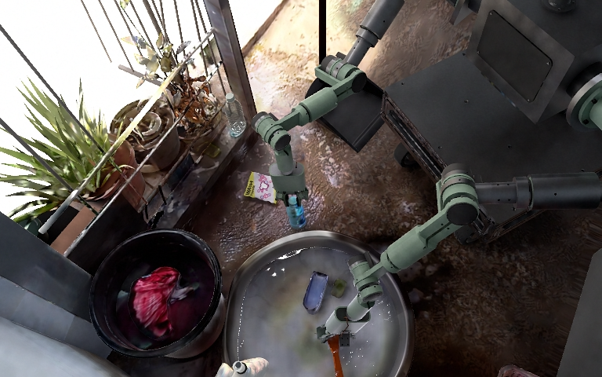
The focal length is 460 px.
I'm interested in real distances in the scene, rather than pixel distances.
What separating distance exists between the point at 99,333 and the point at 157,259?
272mm

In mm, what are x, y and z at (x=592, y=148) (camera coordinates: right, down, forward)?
(791, -107, 1255)

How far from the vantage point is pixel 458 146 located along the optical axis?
1293 mm

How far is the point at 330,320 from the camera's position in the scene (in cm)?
124.1

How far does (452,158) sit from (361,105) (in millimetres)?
648

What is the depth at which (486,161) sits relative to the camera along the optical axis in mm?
1262

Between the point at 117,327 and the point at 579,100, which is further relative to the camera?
the point at 117,327

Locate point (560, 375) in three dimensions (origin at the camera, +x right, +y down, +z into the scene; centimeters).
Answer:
(64.5, 46.4, 114.8)

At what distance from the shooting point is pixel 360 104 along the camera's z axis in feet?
6.078

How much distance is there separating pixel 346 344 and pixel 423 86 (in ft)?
2.585

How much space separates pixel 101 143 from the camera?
4.262 feet

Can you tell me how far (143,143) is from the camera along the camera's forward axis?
4.656ft

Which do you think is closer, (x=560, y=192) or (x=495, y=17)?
(x=560, y=192)

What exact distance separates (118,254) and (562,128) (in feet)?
4.217

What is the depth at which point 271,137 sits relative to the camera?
1182 mm

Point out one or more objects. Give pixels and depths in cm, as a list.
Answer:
- blue plastic bottle (295, 220): 154.4 cm
- red cloth (143, 302): 121.8 cm
- clear water bottle (232, 110): 158.0 cm
- potted plant (142, 42): 138.7 cm

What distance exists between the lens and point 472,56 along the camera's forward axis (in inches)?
48.13
